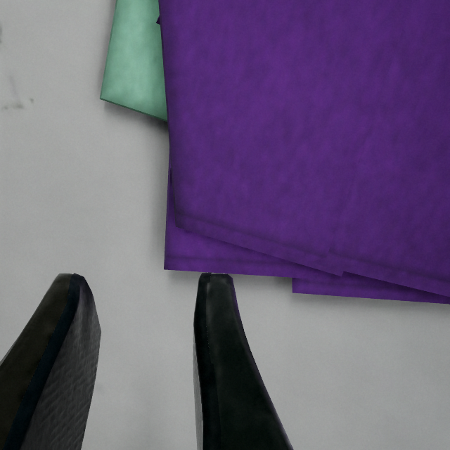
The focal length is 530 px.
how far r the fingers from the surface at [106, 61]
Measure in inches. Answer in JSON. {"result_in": 3.1}
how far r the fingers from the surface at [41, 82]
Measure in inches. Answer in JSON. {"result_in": 3.6}
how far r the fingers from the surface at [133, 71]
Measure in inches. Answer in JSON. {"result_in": 2.9}
